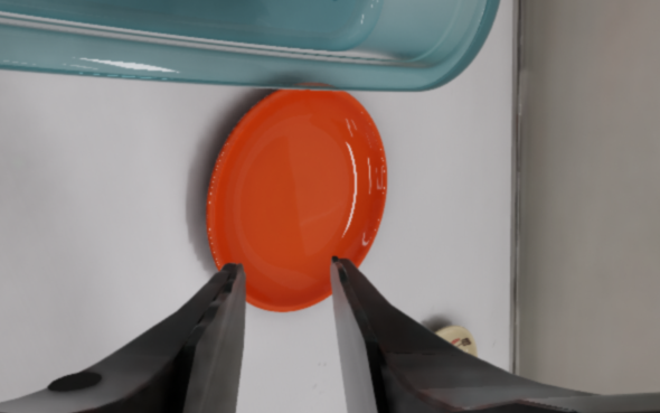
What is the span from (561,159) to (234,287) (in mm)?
490

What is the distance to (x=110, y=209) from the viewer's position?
23.7 cm

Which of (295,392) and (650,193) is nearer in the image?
(295,392)

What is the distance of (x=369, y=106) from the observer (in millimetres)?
353

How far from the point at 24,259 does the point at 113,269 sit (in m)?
0.044

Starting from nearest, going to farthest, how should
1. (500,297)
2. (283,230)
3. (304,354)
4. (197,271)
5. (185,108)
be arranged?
(185,108), (197,271), (283,230), (304,354), (500,297)

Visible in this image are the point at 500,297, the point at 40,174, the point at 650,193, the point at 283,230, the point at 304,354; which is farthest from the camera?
the point at 500,297

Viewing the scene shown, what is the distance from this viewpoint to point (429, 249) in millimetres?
446

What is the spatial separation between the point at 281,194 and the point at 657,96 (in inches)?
14.05

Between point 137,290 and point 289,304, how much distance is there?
102 mm

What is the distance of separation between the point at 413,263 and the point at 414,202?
0.058 metres

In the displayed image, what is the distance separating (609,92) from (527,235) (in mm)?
191

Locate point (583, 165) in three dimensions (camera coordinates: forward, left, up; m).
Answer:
(0.510, -0.260, 0.043)

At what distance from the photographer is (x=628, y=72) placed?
449mm

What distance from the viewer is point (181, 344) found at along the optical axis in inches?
3.30

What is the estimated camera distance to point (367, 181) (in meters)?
0.355

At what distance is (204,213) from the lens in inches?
10.85

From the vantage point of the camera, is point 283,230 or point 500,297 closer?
point 283,230

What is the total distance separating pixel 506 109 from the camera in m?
0.488

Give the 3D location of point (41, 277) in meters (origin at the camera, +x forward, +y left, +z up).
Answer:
(0.221, 0.142, -0.035)

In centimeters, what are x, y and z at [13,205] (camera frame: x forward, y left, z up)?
(20.6, 14.6, 0.0)

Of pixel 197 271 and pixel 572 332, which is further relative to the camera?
pixel 572 332

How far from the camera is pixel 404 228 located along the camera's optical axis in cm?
41.4
